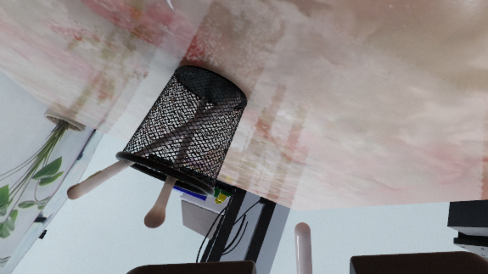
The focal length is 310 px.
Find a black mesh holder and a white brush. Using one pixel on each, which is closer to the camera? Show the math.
Black mesh holder: pixel (209, 86), depth ≈ 30.8 cm
White brush: pixel (302, 269), depth ≈ 12.1 cm
Compare the depths: 12.1 < 30.8
Closer: white brush
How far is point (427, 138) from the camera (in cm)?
25.5
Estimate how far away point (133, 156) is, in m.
0.23
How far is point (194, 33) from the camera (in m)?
0.23
